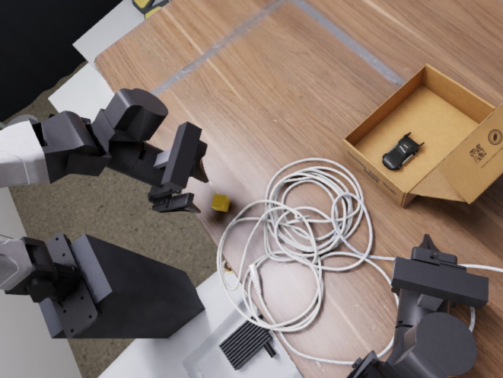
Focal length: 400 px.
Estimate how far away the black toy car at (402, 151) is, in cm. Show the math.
Actual span ≈ 6.6 cm
Endpoints: (386, 167), (414, 141)
Apparent span = √((414 − 386)² + (167 − 141)²) = 38 px
Distance from the camera = focal length × actual span ÷ apparent span = 400 × 6.6 ÷ 38 = 69.5 cm
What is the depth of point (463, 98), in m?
0.67
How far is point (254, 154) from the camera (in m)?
0.77
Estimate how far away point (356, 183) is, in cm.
69.2
